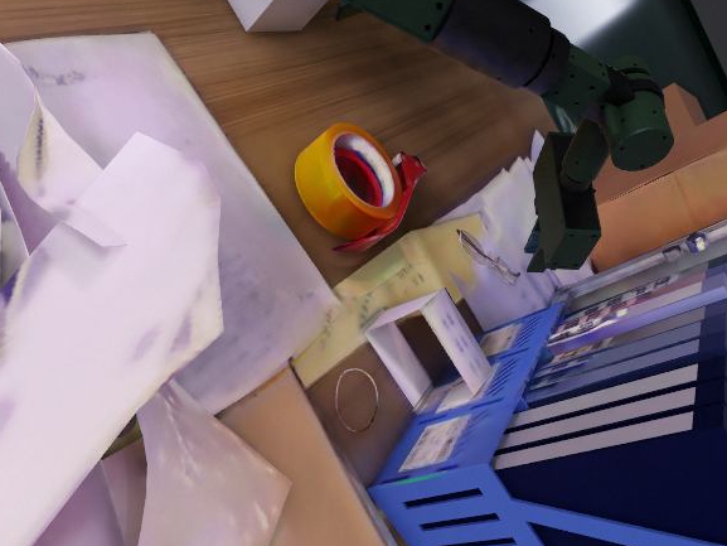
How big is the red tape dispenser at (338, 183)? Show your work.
True size ≈ 12.6 cm
Opposite edges: (297, 160), (401, 218)
Size in pixels = sqrt((401 - 297)^2 + (218 - 160)^2) = 119 px
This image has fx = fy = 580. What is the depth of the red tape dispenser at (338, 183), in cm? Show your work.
Depth = focal length * true size / size in pixels = 580 * 12.6 / 119 = 61.4 cm
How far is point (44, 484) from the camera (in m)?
0.262
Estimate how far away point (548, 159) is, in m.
0.710
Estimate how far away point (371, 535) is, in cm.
53.5
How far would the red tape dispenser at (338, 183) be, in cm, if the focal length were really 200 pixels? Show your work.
Depth = focal length * true size / size in pixels = 200 * 12.6 / 119 = 21.2 cm
